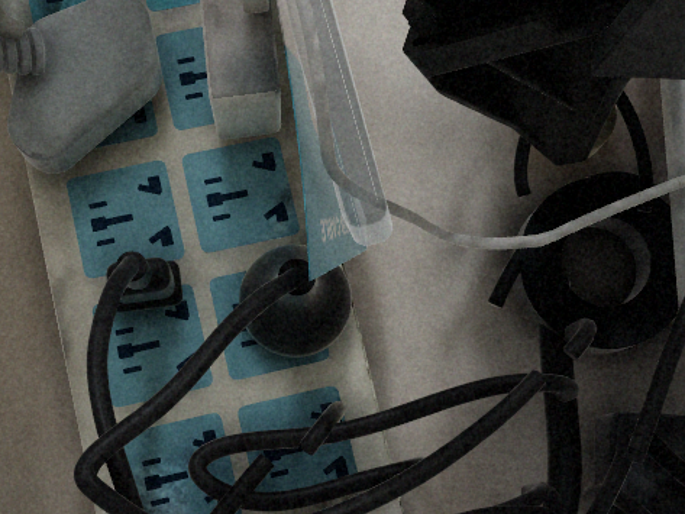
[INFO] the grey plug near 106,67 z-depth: 38.6 cm.
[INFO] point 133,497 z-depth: 30.1 cm.
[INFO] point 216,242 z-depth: 40.1 cm.
